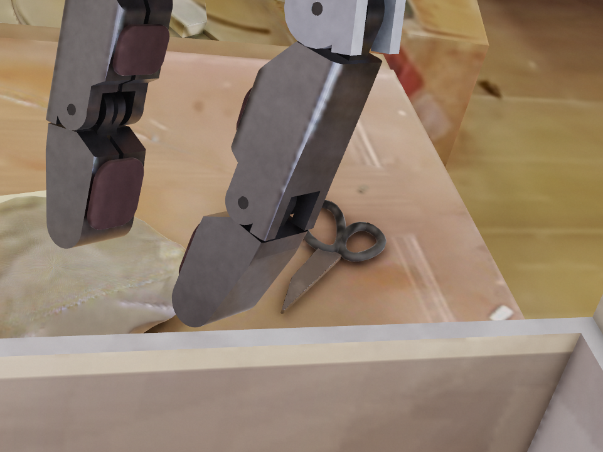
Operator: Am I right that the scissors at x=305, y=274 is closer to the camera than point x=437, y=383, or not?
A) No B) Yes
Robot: A) No
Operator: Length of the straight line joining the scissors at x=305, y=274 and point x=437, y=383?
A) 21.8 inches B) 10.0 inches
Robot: B) 10.0 inches
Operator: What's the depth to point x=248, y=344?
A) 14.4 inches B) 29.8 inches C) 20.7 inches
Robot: C) 20.7 inches
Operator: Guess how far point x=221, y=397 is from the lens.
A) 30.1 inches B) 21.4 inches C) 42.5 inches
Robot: B) 21.4 inches
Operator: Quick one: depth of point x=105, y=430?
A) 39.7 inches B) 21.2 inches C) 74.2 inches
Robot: B) 21.2 inches
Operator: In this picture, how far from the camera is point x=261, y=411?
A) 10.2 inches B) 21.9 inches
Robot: B) 21.9 inches
